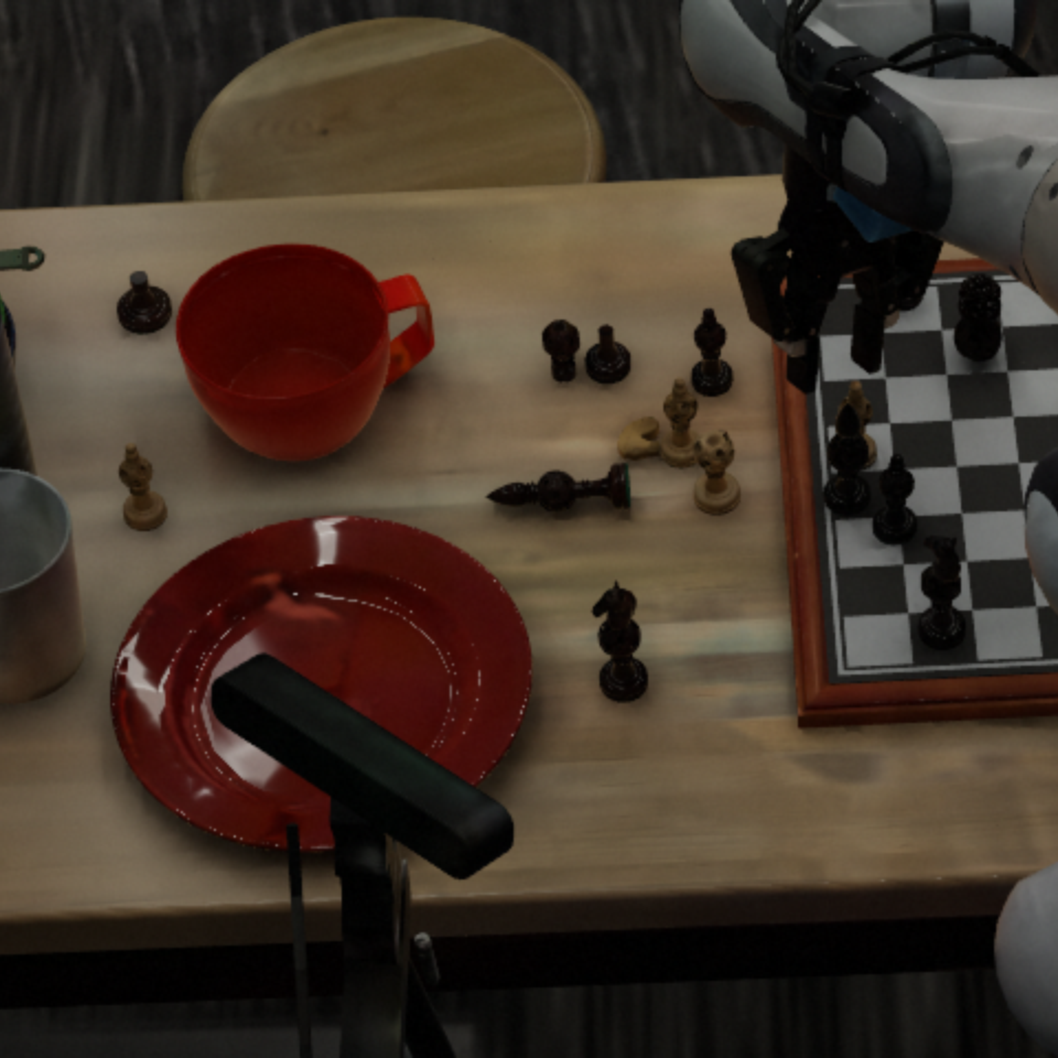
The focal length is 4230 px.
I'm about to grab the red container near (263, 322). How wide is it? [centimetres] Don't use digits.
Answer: Fourteen centimetres
